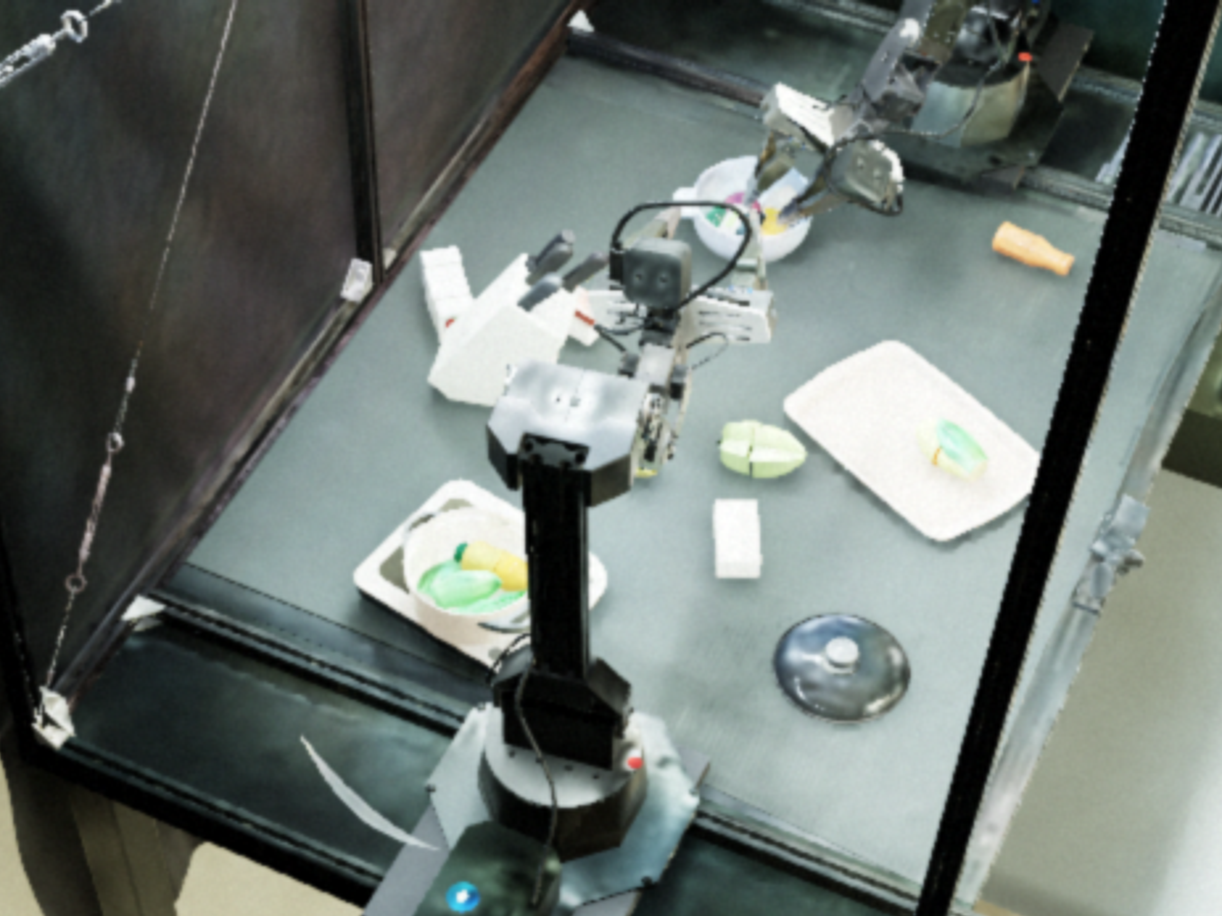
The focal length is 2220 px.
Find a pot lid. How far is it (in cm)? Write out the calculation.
Position in the image: (837, 690)
Edges: (771, 667), (909, 667)
Apparent size = 909 − 771 = 138 px
Physical size ≈ 11.7 cm
Distance from the camera = focal length × physical size ÷ apparent size = 2220 × 11.7 ÷ 138 = 188.2 cm
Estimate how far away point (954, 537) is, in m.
1.977
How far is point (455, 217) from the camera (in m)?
2.255
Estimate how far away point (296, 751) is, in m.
1.860
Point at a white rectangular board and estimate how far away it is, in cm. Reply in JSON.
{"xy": [859, 399], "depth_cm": 207.9}
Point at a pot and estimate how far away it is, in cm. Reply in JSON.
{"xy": [452, 526], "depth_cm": 190.2}
